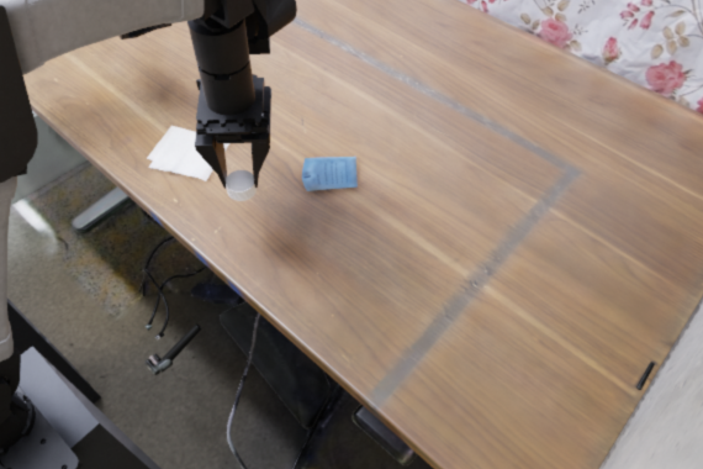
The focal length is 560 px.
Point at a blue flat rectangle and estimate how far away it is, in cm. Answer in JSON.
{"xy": [324, 168], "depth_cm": 84.3}
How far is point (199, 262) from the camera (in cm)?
178.2
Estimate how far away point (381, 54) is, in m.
1.010
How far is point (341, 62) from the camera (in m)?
0.997
